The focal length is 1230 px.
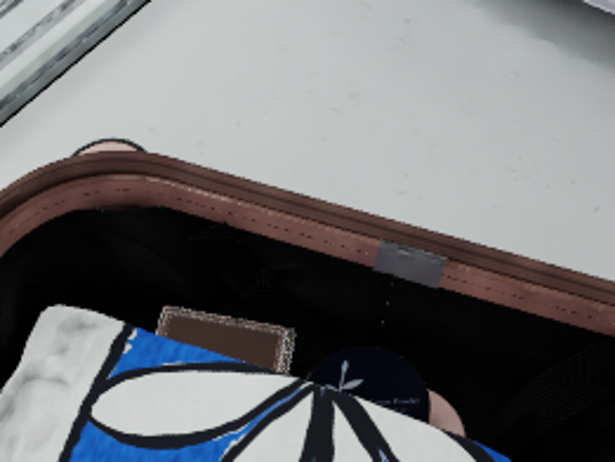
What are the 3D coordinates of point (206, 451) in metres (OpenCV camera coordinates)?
(-0.045, 0.098, 0.541)

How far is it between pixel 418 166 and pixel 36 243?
0.248 m

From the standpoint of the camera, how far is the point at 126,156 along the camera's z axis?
57.9 cm

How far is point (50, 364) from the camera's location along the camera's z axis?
0.567m

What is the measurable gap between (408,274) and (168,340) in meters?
0.118

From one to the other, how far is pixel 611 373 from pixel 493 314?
0.192 ft

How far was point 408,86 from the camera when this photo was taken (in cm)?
77.1

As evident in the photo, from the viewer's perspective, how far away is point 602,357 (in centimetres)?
57.9

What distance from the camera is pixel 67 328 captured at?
589 millimetres

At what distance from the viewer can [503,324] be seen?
0.592 m

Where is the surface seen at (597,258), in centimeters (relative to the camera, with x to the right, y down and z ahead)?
(16.1, 1.6, 71.2)

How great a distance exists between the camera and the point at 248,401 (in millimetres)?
560

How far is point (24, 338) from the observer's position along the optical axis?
623 millimetres

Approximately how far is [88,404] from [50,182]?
0.361ft

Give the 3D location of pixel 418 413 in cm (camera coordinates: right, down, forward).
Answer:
(5.1, 8.5, 58.0)

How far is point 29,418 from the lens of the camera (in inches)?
21.36
